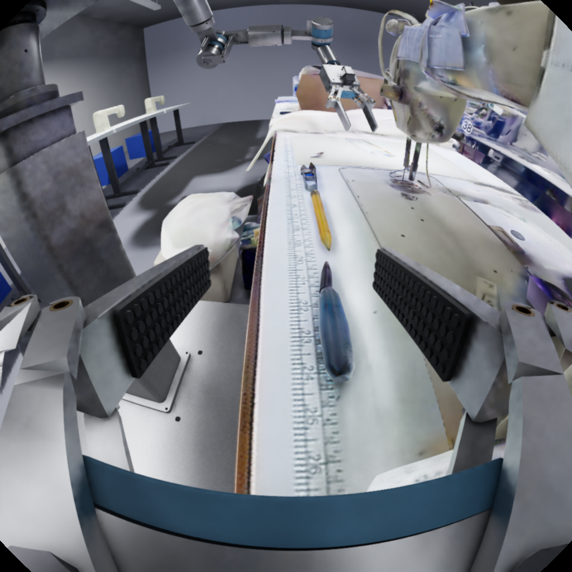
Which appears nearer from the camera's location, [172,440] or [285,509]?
[285,509]

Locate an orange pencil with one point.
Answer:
(318, 201)

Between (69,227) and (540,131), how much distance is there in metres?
0.439

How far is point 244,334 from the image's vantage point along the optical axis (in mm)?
689

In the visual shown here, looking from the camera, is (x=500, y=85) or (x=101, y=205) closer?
(x=500, y=85)

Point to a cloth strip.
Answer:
[422,49]

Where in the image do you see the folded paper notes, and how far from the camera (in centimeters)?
[440, 39], 11.3 centimeters

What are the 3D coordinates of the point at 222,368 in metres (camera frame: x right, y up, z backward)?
(-0.157, -0.202, -0.613)

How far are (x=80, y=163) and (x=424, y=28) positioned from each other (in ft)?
1.403

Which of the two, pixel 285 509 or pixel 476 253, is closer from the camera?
pixel 285 509

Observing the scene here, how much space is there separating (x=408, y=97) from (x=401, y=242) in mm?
179

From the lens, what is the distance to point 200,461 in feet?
1.456

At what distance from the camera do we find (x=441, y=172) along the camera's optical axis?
1.336ft

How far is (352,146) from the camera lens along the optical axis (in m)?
0.506

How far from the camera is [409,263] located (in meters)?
0.090

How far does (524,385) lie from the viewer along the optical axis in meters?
0.021

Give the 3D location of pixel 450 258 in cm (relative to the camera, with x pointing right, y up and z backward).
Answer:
(15.7, 2.6, -21.8)

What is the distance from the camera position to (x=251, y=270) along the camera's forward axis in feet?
3.850

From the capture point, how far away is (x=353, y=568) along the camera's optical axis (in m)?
0.010

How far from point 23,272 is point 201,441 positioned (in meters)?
0.470
